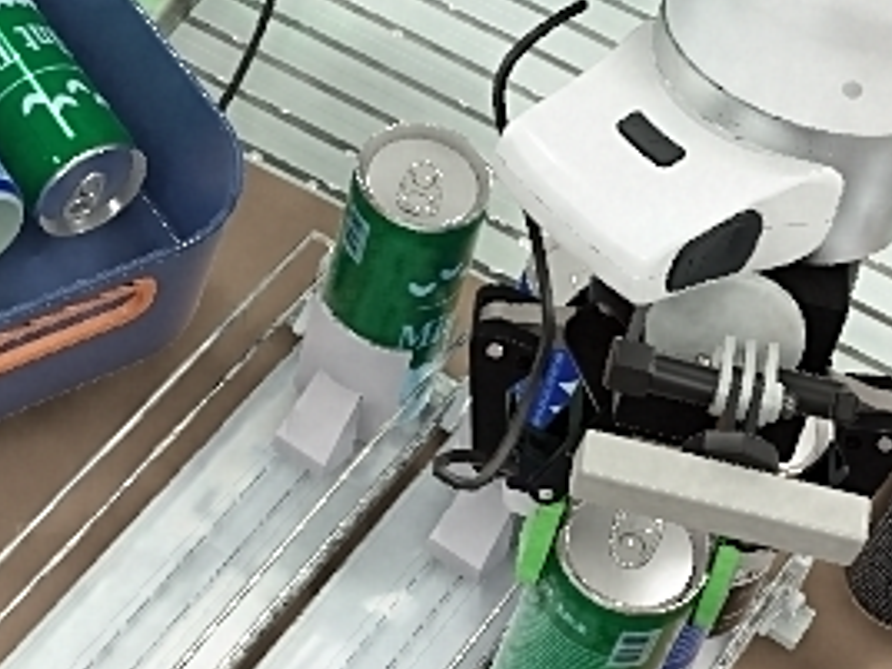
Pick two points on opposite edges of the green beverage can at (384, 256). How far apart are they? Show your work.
Real size: about 5.1 cm
Edge pixels: (336, 243), (465, 280)
Apparent size = sqrt((465 - 336)^2 + (280 - 243)^2) = 134 px
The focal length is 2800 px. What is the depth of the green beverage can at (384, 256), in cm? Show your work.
Depth = focal length * real size / apparent size = 2800 * 5.1 / 134 = 106.6 cm
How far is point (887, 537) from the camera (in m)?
1.082
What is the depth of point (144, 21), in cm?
116.4
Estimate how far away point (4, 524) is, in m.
1.090
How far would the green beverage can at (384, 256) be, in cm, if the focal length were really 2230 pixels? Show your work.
Depth = focal length * real size / apparent size = 2230 * 5.1 / 134 = 84.9 cm
